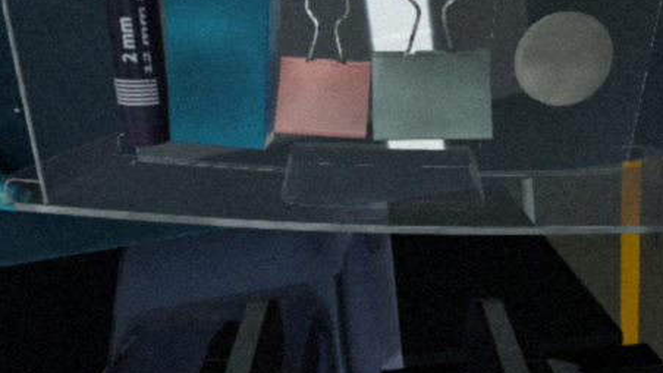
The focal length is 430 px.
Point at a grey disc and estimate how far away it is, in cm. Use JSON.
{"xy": [558, 65], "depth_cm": 13.9}
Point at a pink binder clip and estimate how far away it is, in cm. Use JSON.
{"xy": [316, 107], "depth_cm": 15.1}
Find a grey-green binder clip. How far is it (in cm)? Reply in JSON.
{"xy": [442, 94], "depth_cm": 15.1}
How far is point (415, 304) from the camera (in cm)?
32.7
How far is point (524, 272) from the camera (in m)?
0.347
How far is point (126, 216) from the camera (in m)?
0.121
